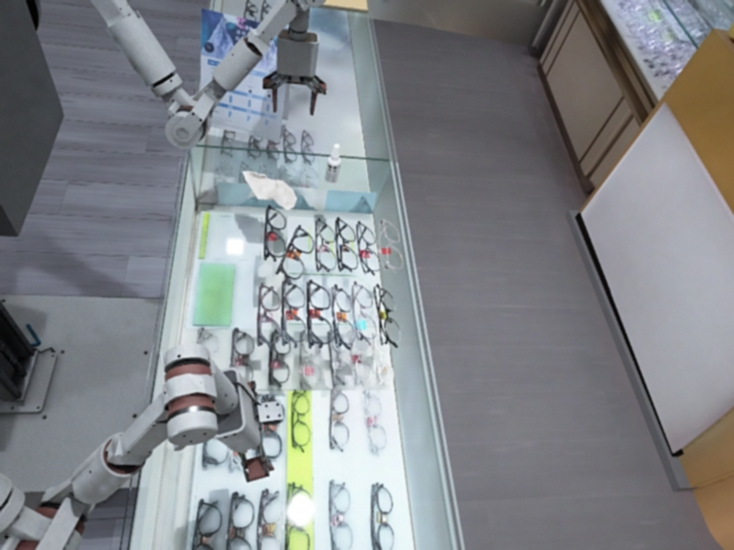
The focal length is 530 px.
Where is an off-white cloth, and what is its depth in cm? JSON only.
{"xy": [284, 197], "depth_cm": 126.1}
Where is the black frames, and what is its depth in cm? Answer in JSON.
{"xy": [395, 334], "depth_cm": 109.7}
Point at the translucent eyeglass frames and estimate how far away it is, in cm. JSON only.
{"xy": [370, 326], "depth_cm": 110.0}
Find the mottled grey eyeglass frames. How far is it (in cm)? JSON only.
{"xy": [328, 263], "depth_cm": 117.2}
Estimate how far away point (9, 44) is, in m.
0.70
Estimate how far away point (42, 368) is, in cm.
143.1
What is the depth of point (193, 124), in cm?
100.4
